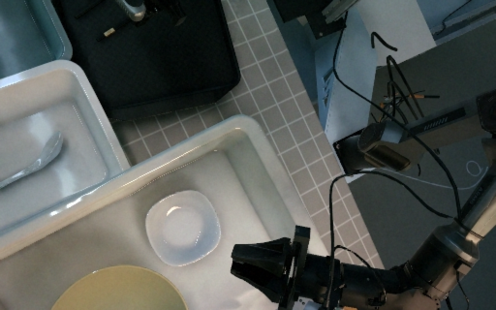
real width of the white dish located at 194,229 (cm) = 12.7
